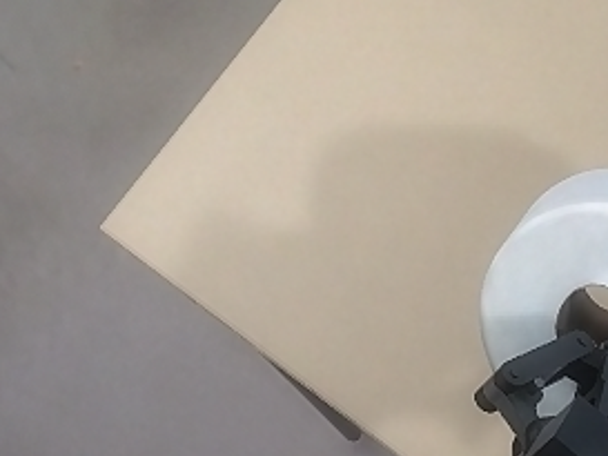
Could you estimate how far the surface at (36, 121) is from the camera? ~188.4 centimetres
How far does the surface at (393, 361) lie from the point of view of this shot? ~86.0 centimetres
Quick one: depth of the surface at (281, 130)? ~92.3 centimetres
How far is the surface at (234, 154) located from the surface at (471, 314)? ~19.0 centimetres
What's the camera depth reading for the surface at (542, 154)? ~88.1 centimetres
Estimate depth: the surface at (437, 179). ~89.0 centimetres
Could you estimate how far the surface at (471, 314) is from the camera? ~85.9 centimetres
